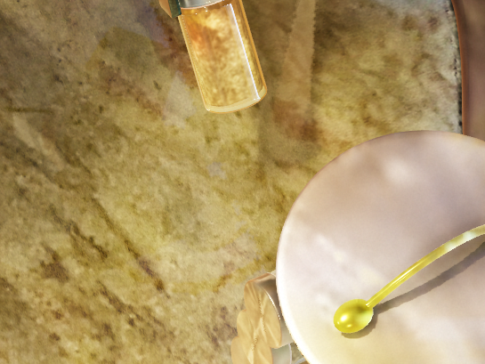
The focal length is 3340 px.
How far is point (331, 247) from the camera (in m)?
1.992
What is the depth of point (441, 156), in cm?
201.7
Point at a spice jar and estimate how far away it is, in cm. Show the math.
Pixel: (239, 81)
Opposite edges: (186, 48), (249, 30)
Size in pixels = √((249 - 186)² + (48 - 30)²) = 66 px
Real size ≈ 4.4 cm
Depth = focal length × real size / size in pixels = 3340 × 4.4 / 66 = 222.7 cm
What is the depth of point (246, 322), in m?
2.070
